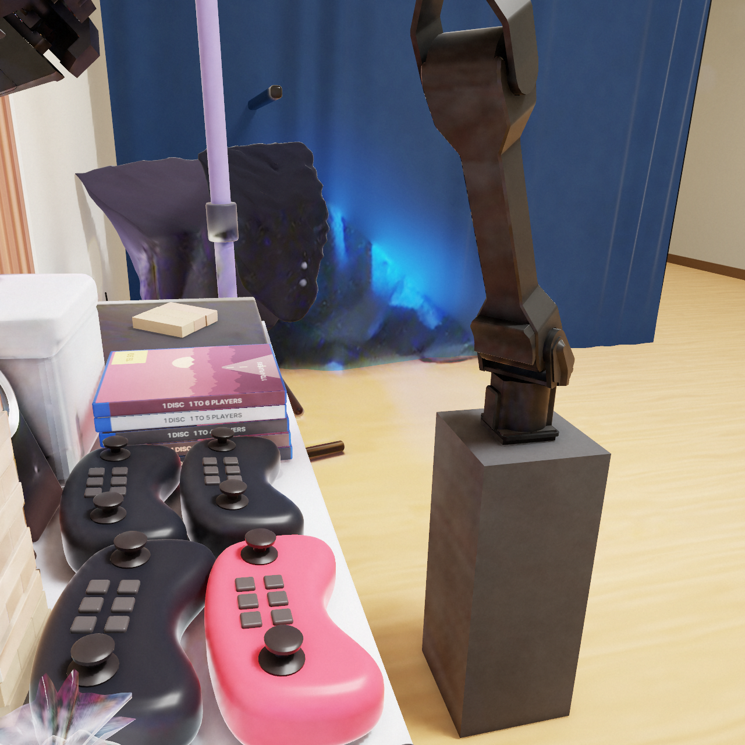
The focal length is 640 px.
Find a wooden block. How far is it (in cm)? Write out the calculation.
Location: (173, 329)
Edge pixels: (132, 318), (194, 330)
Span in pixels = √((194 - 132)² + (330 - 318)²) = 63 px
Physical span ≈ 8.0 cm
Depth = focal length · physical span / span in pixels = 640 · 8.0 / 63 = 81.3 cm
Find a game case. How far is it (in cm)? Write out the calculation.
Location: (216, 382)
Edge pixels: (98, 384), (279, 371)
Span in pixels = √((279 - 98)² + (384 - 371)²) = 181 px
Physical span ≈ 16.7 cm
Depth = focal length · physical span / span in pixels = 640 · 16.7 / 181 = 59.0 cm
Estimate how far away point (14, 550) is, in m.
0.35
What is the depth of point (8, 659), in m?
0.33
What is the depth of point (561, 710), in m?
0.76
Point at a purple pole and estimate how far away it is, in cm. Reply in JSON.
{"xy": [217, 209], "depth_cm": 107.6}
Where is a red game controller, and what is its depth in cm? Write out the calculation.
Location: (280, 644)
Edge pixels: (209, 673), (334, 622)
Span in pixels = √((334 - 209)² + (673 - 622)²) = 135 px
Physical span ≈ 7.0 cm
Depth = focal length · physical span / span in pixels = 640 · 7.0 / 135 = 33.2 cm
